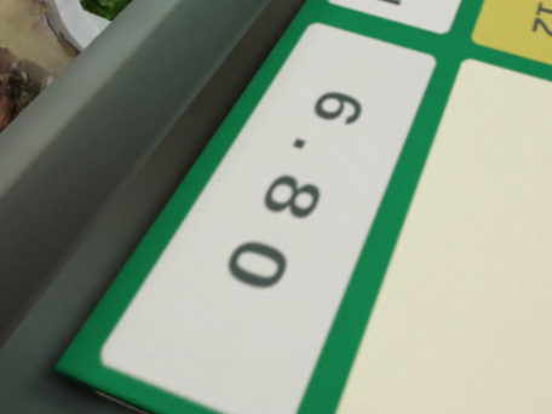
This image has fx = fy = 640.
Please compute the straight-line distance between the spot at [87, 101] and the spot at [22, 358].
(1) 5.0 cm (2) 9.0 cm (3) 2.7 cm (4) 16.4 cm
(2)
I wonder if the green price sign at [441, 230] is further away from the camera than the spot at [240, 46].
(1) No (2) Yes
(1)
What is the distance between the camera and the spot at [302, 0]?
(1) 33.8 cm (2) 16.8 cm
(1)
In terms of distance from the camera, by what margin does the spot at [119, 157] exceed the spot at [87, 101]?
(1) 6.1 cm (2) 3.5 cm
(2)
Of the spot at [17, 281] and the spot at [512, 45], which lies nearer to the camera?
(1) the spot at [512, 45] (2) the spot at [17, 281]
(2)
